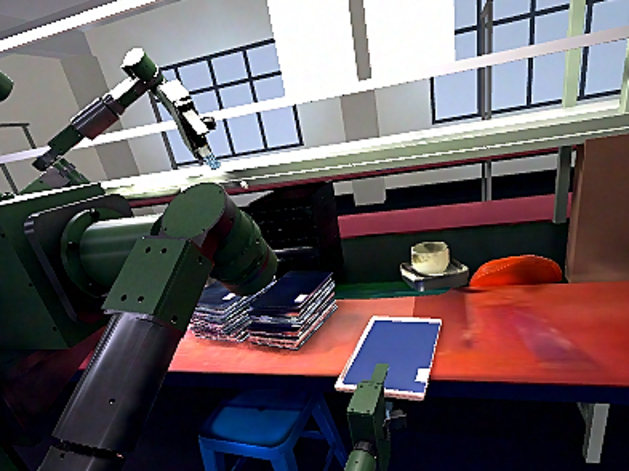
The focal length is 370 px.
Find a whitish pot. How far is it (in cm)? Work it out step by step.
Pixel: (424, 266)
Edge pixels: (401, 269), (459, 262)
Size in the image = sqrt((459 - 401)^2 + (269 - 262)^2) = 58 px
Actual size ≈ 18.3 cm
Depth = focal length * actual size / size in the image = 370 * 18.3 / 58 = 116.7 cm
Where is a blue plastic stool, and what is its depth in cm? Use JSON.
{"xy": [240, 410], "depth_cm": 112.1}
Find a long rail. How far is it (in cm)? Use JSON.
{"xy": [373, 154], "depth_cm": 103.4}
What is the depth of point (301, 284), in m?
1.047
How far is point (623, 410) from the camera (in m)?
1.427
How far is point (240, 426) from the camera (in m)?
1.059
